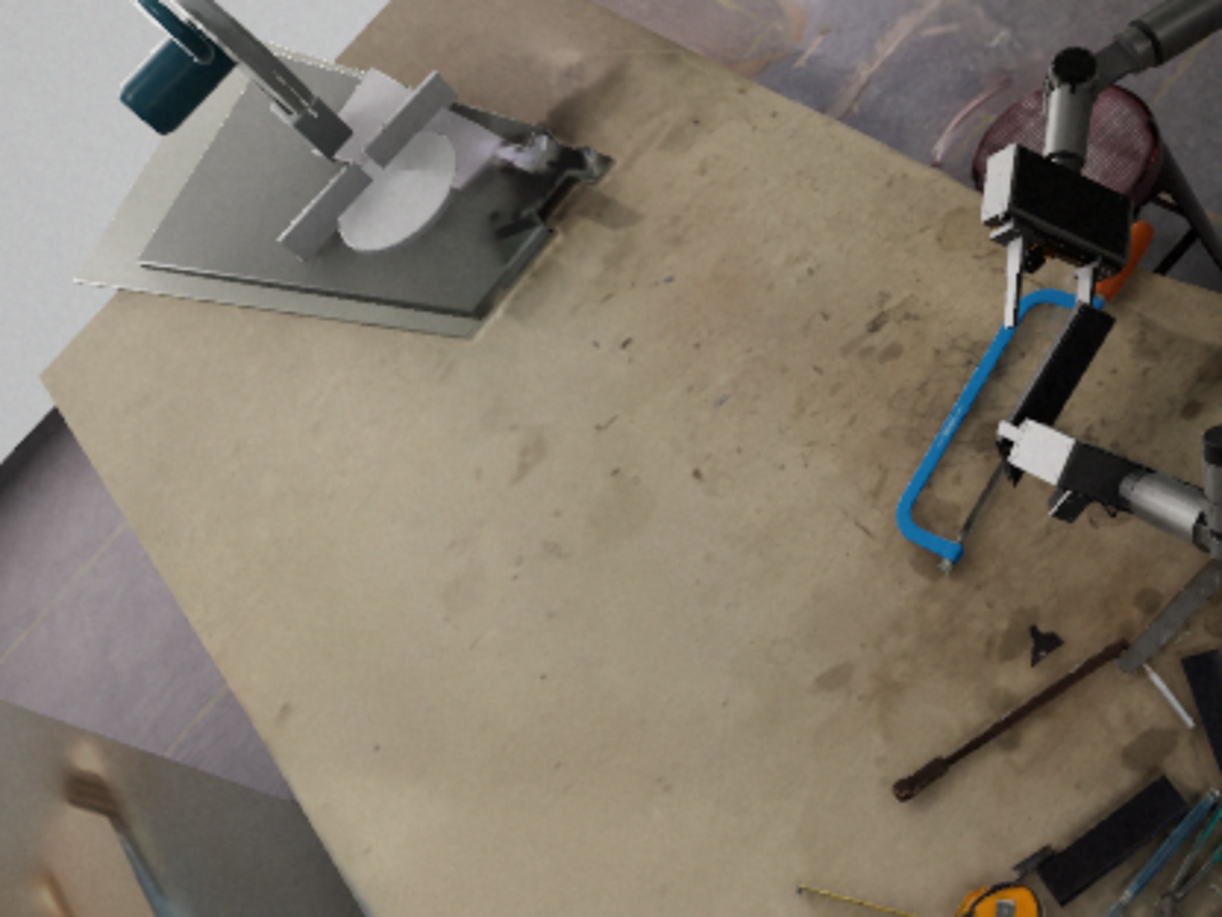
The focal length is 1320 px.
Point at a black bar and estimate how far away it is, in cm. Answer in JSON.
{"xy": [1088, 868], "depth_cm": 128.0}
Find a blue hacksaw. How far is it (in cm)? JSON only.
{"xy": [962, 407], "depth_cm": 160.3}
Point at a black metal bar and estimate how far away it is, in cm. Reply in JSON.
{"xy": [1047, 395], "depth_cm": 129.3}
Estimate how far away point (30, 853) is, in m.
1.925
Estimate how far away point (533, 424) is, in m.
1.927
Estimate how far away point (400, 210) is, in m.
2.238
